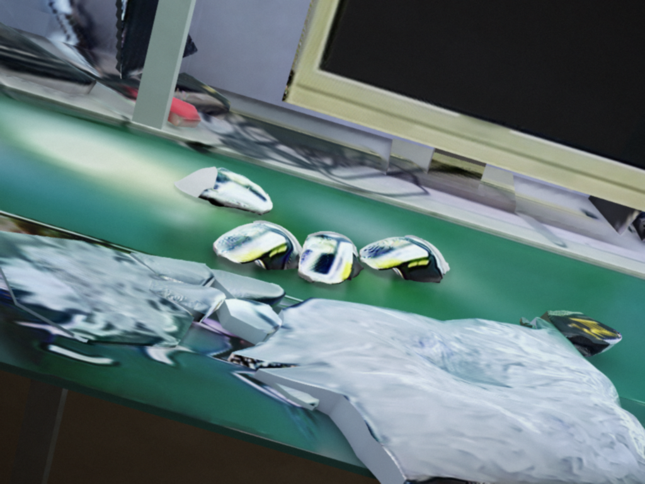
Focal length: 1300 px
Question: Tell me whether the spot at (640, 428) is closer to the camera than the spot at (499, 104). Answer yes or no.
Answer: Yes

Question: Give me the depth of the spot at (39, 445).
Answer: 5.3 ft

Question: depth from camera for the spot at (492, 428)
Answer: 4.1 ft

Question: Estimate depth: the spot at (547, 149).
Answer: 6.2 ft

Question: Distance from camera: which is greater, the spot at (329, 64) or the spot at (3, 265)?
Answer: The spot at (329, 64)

